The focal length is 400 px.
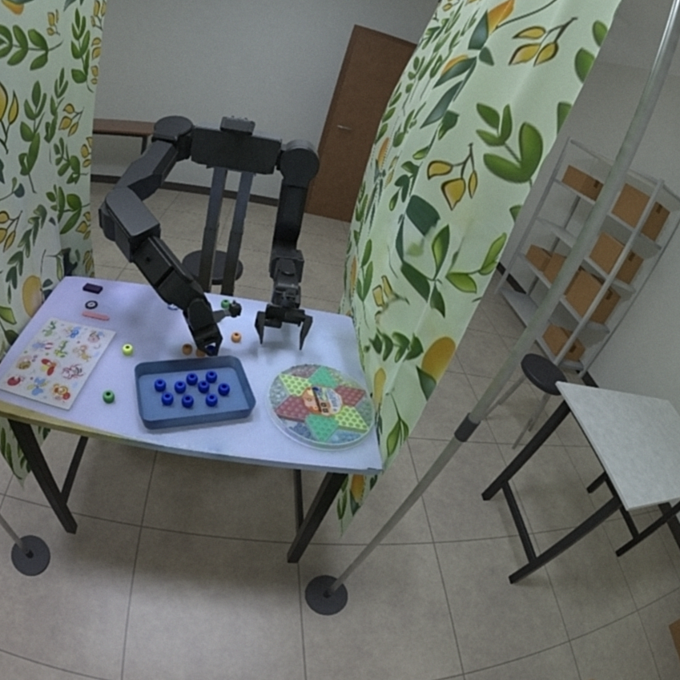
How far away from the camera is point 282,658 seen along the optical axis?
3.372 ft

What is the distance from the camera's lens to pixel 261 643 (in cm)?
105.3

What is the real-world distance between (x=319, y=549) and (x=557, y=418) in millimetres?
1087

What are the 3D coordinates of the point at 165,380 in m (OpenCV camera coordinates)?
(-0.418, 0.094, 0.900)

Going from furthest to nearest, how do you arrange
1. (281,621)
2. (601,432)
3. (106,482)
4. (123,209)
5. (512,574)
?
1. (512,574)
2. (106,482)
3. (601,432)
4. (281,621)
5. (123,209)

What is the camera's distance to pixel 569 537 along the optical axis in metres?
1.232

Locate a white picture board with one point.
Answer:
[55,383]

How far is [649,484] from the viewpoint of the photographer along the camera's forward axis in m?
1.095

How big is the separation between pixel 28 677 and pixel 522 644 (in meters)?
1.844

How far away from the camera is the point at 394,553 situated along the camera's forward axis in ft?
4.844

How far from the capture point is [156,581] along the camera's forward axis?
111.1 centimetres

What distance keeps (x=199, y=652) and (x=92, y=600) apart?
40.4cm

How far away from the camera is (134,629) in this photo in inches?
37.33

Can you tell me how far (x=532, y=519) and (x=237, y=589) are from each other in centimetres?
148.6

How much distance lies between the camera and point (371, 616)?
1232 millimetres

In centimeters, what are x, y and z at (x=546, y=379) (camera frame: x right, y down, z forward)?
(113.3, 20.6, 200.2)

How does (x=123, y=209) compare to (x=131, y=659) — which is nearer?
(x=123, y=209)

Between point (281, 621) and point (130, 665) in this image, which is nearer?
point (130, 665)
